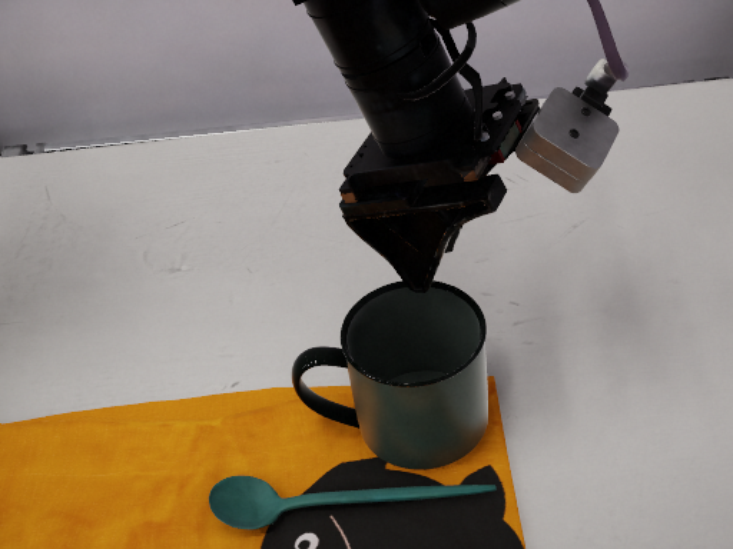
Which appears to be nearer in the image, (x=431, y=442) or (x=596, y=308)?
(x=431, y=442)

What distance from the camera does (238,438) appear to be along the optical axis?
33.48 inches

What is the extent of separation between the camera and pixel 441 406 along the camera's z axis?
772mm

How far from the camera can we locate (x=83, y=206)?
1.051 meters

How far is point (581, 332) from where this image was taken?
89.1 centimetres

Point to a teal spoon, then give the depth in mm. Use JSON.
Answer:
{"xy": [245, 501], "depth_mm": 806}

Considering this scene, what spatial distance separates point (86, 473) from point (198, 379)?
0.104 metres

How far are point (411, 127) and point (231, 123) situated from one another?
518 mm

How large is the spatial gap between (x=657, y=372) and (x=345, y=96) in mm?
443

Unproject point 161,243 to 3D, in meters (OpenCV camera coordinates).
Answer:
(-0.162, -0.024, 1.007)

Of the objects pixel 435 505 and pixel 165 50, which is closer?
pixel 435 505

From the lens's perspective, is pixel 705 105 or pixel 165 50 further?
pixel 165 50

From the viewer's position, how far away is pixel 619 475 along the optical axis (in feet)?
2.625

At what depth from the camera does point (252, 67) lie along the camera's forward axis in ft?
3.757

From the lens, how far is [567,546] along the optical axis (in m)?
0.766

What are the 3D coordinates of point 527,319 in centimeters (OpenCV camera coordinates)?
(11.4, 3.2, 90.5)

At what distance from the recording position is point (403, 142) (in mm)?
703

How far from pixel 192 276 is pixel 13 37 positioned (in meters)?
0.309

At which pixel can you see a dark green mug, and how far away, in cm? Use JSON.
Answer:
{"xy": [404, 413], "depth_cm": 77.4}
